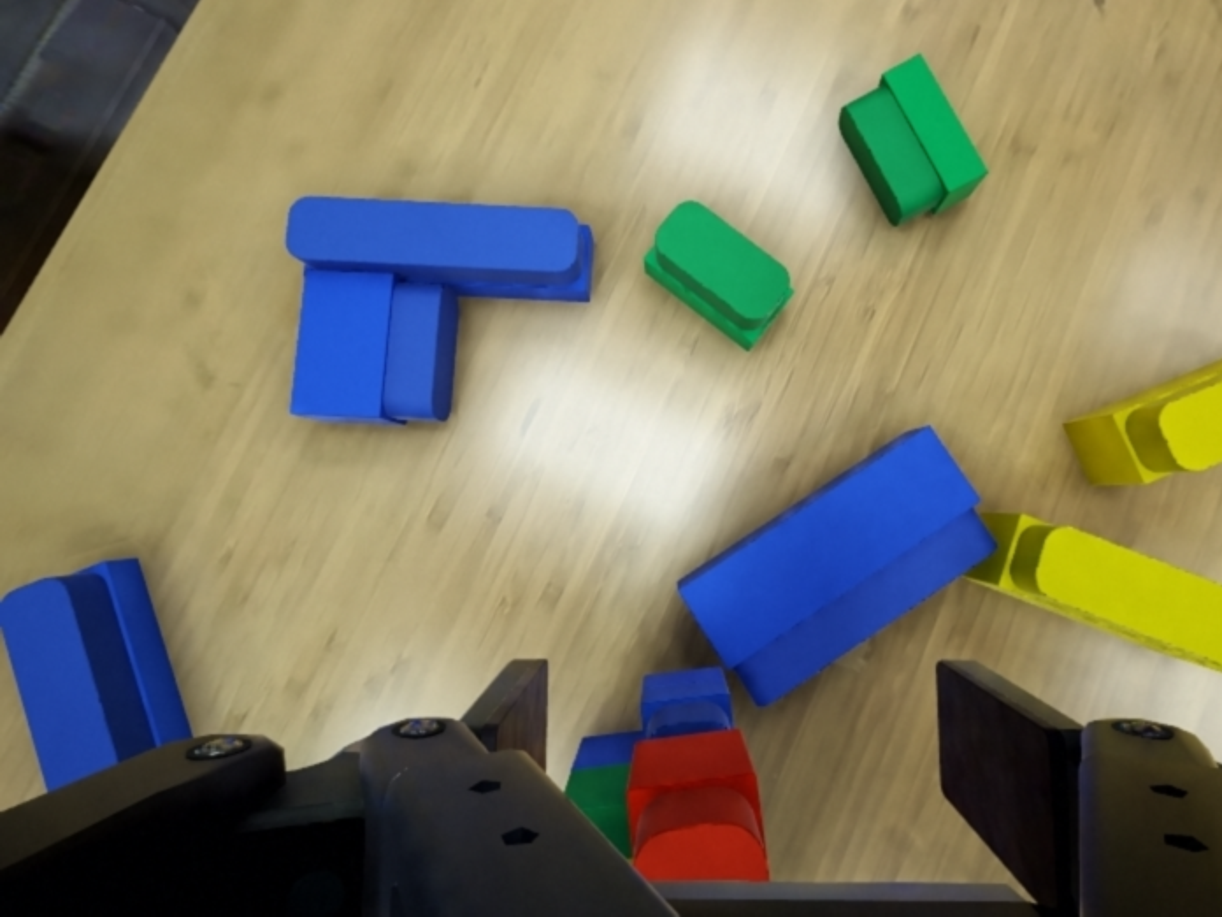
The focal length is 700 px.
What's the blue long block located at 880,547's width?
1. 2.9 centimetres
2. 6.1 centimetres

2

Can you tell how far the blue long block located at 880,547 is from the camera?
1. 15.3 centimetres
2. 29.1 centimetres

2

Longest visible extent of the green block located at 736,285?
1. 3.7 centimetres
2. 6.5 centimetres

2

What's the physical length of the blue long block located at 880,547?
1. 12.6 centimetres
2. 5.9 centimetres

1

